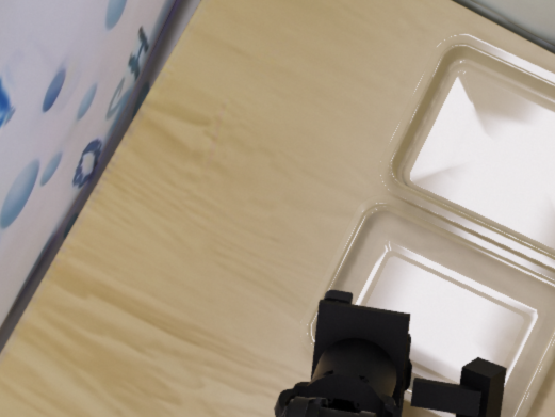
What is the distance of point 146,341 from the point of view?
2325 mm

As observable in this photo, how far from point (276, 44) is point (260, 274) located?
181 mm

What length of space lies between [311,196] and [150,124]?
0.14 metres

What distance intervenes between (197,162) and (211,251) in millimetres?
70

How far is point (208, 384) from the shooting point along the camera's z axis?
231.4 centimetres

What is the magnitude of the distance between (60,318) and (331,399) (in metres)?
0.32

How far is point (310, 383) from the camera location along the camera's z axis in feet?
6.88

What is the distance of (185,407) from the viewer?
231.2 cm

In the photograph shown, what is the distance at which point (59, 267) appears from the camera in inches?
92.17

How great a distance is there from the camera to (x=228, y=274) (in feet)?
7.64

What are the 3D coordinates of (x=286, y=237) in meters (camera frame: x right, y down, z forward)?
(0.007, 0.022, 2.333)

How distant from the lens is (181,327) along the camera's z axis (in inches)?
91.52

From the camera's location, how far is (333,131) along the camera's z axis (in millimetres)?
2346

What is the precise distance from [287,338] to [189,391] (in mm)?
85

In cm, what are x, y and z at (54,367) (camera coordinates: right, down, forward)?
(-17.0, 12.1, 232.6)

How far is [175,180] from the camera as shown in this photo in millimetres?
2348

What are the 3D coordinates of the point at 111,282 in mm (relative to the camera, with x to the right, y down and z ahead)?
(-127, 56, 2336)

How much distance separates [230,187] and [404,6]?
0.20 meters
